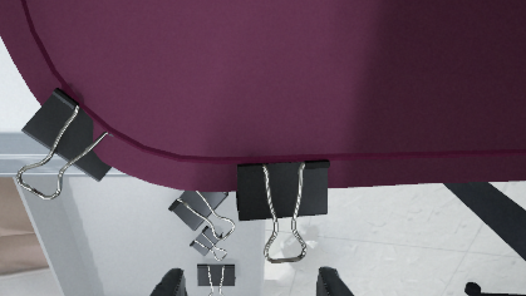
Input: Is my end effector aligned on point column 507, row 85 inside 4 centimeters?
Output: no
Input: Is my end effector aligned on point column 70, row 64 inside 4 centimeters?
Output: no
